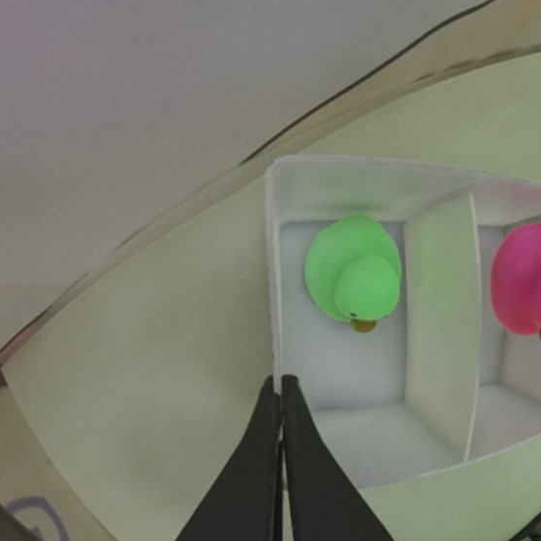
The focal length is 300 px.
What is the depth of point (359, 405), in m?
0.159
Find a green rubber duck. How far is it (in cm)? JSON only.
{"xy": [341, 256], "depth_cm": 13.2}
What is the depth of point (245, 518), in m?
0.041
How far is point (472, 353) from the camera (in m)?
0.093
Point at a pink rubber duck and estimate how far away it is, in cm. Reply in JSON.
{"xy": [518, 304], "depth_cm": 9.6}
